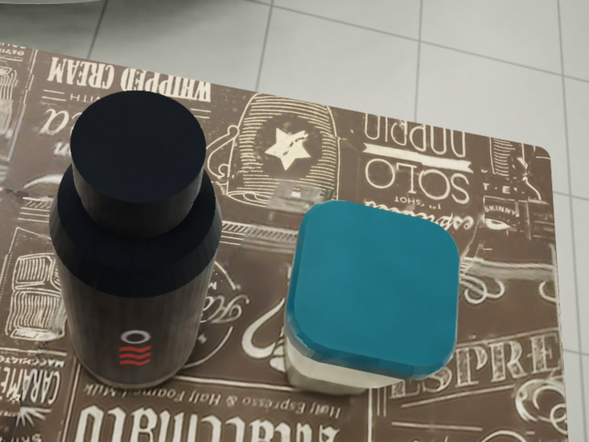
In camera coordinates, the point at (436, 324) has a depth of 45.1 cm.
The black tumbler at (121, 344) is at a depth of 44.4 cm.
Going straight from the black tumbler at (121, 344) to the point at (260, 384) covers 13.7 cm.
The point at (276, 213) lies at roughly 61.5 cm from the camera.
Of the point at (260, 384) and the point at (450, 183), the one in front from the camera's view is the point at (260, 384).
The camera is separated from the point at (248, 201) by 61.6 cm.
